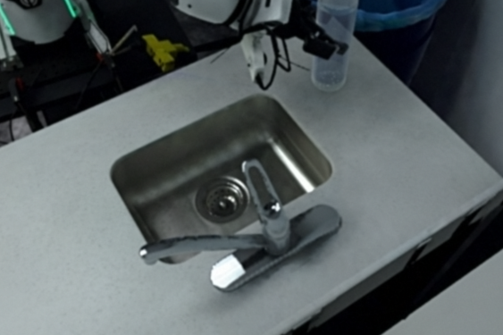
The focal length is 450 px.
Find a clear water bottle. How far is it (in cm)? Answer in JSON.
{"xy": [333, 76], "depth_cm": 92.4}
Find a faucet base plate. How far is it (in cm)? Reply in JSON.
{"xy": [223, 270], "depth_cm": 75.9}
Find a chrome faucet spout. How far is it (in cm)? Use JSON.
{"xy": [179, 247], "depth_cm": 64.3}
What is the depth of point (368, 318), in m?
1.611
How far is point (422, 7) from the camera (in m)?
1.148
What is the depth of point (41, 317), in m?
0.731
